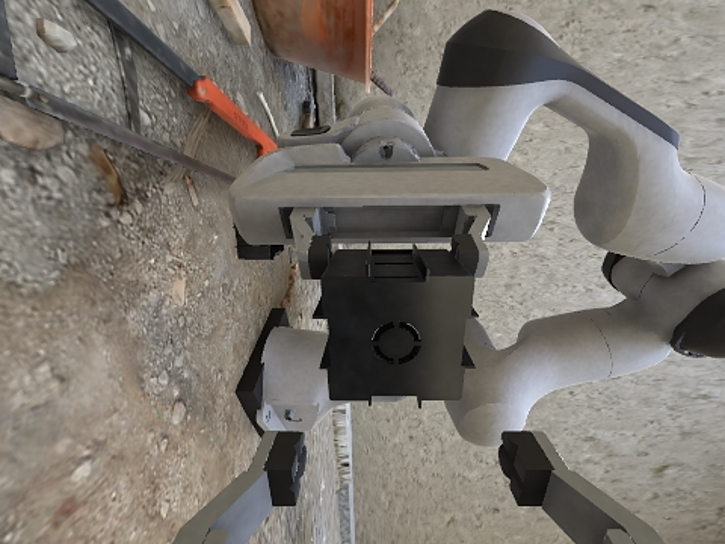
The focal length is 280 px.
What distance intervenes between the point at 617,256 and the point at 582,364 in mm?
190

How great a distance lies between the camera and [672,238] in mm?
299

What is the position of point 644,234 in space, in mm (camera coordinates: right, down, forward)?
(316, -41, 303)

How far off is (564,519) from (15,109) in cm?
30.1

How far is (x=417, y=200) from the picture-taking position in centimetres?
16.5

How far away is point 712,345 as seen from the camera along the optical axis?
32.4cm

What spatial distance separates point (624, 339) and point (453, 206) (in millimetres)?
419

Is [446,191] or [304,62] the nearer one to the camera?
[446,191]

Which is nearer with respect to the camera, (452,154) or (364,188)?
(364,188)

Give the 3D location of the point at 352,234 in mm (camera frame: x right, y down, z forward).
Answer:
(-6, -24, 186)

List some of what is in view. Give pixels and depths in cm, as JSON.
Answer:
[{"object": "black plastic electrical box", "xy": [366, 301], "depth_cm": 11.9}, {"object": "loose pebble", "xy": [56, 35], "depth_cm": 17.1}, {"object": "small flat stone", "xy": [30, 129], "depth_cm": 15.9}, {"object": "dark flat metal bar", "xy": [133, 111], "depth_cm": 22.8}, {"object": "wooden stick", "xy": [228, 18], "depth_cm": 35.5}]

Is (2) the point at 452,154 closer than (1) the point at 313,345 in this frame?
Yes

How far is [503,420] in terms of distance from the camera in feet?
1.17

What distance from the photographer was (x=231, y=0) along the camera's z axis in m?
0.34

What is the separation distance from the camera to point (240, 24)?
36.5cm

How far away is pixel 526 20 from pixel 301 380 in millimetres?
475

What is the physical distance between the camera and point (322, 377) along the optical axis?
432mm

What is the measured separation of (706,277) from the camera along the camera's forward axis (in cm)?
33.5
